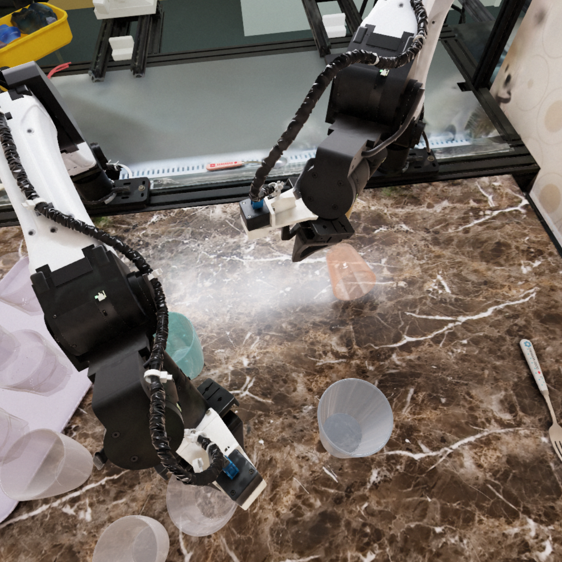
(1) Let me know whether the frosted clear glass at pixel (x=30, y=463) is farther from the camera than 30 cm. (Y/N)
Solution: Y
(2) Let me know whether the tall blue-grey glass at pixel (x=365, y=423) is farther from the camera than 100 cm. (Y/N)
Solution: N
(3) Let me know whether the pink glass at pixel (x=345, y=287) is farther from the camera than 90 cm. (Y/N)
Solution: N
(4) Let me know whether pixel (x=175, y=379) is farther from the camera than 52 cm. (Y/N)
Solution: N
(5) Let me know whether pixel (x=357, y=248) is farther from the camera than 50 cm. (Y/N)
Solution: Y
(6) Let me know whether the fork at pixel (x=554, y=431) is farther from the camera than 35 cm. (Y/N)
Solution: Y
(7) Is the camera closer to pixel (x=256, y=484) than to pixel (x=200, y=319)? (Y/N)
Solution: Y
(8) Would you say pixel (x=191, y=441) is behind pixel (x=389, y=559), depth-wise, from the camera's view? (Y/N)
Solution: N
